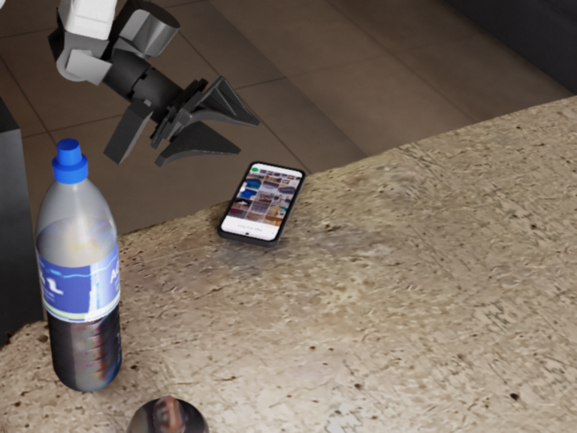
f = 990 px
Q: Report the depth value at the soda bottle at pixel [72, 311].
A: Estimated at 0.94 m.
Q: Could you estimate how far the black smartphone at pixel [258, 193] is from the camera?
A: It's roughly 1.30 m from the lens.
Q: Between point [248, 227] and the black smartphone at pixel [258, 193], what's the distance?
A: 0.07 m or so.
